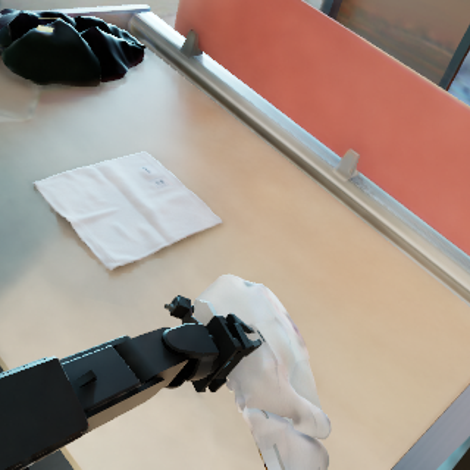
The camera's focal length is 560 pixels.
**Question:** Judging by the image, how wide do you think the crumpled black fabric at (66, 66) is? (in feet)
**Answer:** 0.5

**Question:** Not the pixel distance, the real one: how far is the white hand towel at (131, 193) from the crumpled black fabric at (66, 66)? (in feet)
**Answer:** 1.6

